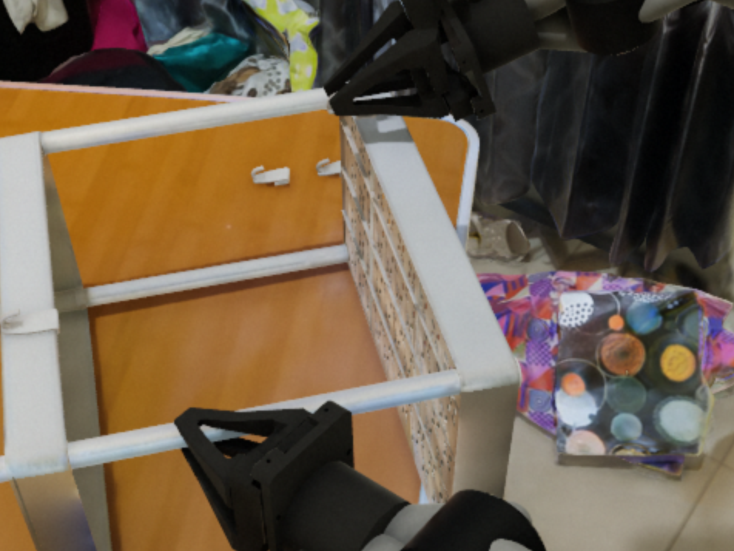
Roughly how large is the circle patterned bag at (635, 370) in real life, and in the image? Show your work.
True span ≈ 26.1 cm
Edges: (635, 291), (635, 454)
Span in the image = 454 − 291 = 163 px
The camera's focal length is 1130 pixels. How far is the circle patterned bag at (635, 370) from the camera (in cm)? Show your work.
Distance from the camera = focal length × true span / span in the image = 1130 × 26.1 / 163 = 180.9 cm
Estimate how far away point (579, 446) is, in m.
1.727
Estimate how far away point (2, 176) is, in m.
0.814
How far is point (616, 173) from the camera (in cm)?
187.0
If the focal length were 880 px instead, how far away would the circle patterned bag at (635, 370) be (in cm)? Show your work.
Distance from the camera = focal length × true span / span in the image = 880 × 26.1 / 163 = 140.9 cm
